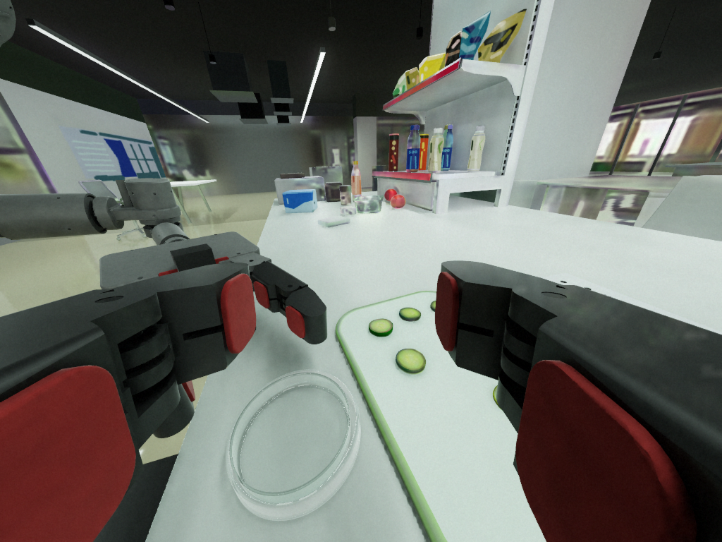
Which is farther from the spot the photo was taken from, the clear petri dish located at (282, 428) or the snack bag located at (472, 41)? Answer: snack bag
I'd like to know which is nearer the camera: pixel (465, 425) or the clear rectangular dish located at (362, 202). Answer: pixel (465, 425)
Depth to pixel (342, 509), please. Use inches. Leave out the unit. Answer: 6
